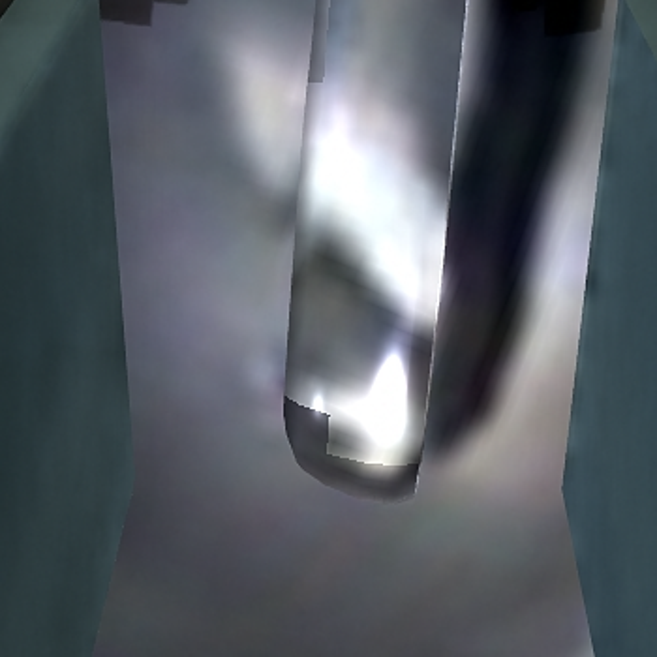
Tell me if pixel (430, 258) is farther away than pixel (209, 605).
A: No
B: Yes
A
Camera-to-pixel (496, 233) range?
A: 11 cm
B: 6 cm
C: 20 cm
A
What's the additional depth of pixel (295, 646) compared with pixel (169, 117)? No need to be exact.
2 cm
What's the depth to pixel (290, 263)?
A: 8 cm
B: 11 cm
B
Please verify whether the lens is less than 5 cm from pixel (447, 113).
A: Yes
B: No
B
